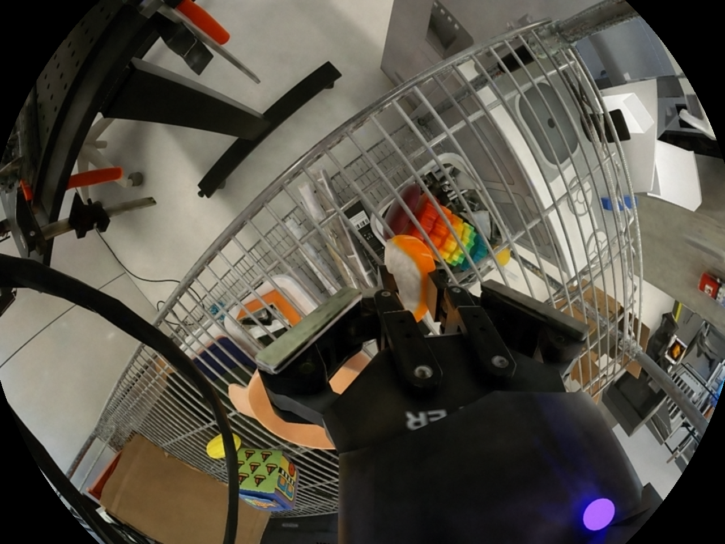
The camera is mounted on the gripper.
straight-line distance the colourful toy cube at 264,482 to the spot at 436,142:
42 centimeters.
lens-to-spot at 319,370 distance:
8 centimeters.
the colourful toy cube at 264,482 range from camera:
25 centimeters.
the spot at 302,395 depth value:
8 centimeters.
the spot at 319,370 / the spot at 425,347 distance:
4 centimeters.
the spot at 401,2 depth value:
31 centimeters.
